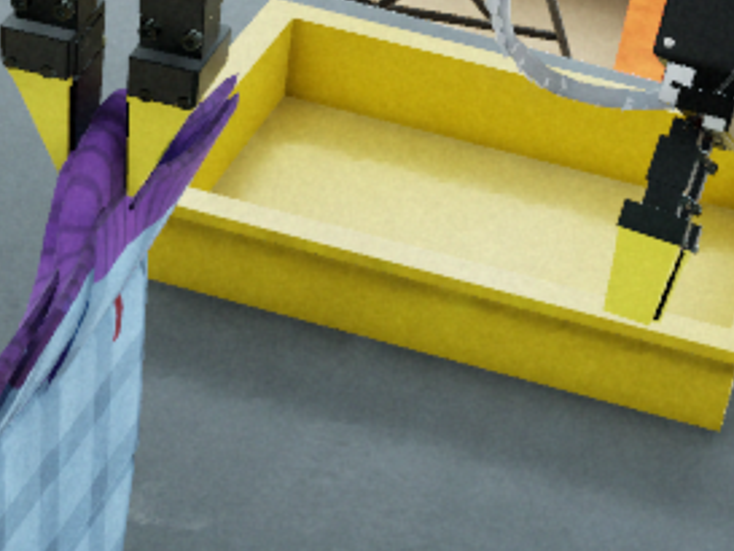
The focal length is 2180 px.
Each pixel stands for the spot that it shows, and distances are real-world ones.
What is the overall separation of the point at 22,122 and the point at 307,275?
0.27 metres

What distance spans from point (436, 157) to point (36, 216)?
27.4cm

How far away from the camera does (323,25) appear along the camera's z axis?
145.7 cm

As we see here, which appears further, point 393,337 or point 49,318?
point 393,337

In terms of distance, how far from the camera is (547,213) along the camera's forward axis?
4.594 feet

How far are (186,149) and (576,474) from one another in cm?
53.1

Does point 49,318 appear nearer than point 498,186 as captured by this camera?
Yes

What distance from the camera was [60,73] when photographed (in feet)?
1.99

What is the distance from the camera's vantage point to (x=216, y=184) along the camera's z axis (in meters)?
1.38

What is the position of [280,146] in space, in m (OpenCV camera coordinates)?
(-0.056, -0.084, 1.432)

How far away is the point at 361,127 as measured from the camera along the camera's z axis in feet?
4.81

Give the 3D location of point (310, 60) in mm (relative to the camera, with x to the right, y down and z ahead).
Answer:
(-38, -145, 1473)

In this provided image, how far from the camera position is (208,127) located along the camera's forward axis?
680 millimetres

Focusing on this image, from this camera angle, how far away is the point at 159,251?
50.18 inches

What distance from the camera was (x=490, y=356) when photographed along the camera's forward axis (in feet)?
4.08

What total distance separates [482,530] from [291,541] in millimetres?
100

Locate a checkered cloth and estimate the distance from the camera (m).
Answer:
(55,434), 0.699 m
